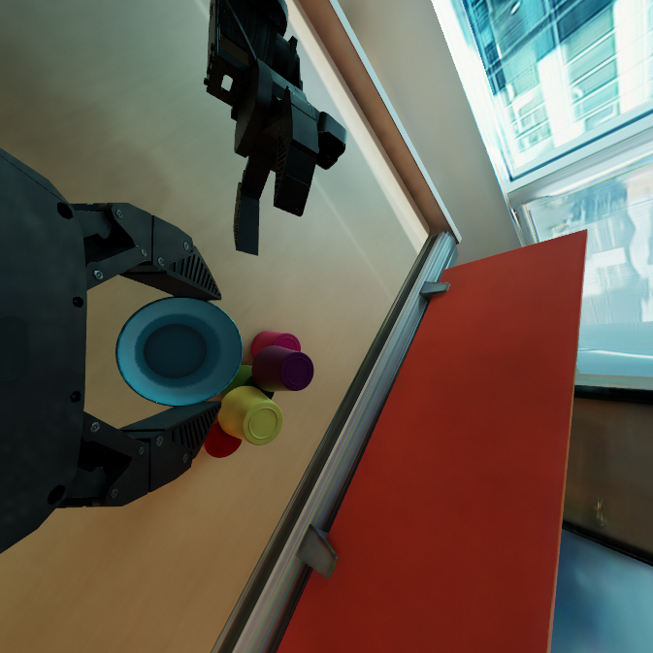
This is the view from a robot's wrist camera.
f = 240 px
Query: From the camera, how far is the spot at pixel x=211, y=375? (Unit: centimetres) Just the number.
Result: 21.0
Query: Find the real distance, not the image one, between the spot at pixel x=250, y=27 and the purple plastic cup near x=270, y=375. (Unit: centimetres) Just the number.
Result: 39.2
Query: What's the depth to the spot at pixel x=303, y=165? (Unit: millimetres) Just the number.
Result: 212
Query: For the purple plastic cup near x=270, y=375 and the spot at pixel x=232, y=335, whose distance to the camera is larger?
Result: purple plastic cup near x=270, y=375
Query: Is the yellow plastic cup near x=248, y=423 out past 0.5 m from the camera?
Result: no
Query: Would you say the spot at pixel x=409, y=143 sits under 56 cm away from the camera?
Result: no
